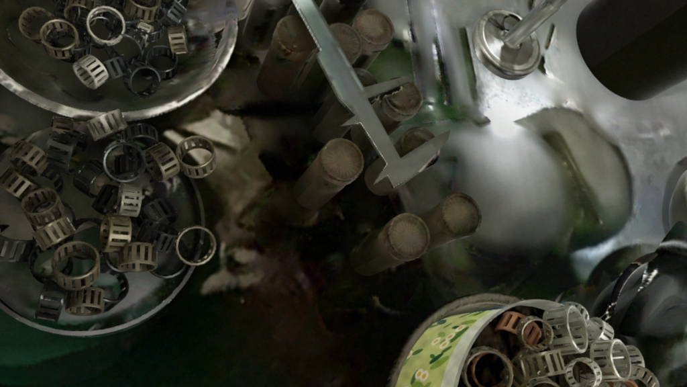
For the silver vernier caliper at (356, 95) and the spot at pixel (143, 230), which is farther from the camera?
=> The silver vernier caliper at (356, 95)
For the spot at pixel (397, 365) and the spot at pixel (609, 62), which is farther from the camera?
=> The spot at pixel (609, 62)
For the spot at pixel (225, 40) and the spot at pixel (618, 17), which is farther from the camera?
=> The spot at pixel (618, 17)
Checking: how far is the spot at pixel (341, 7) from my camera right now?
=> Around 55.9 cm
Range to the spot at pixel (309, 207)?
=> Around 56.2 cm
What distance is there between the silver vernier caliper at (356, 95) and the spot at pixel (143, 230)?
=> Around 21.3 cm
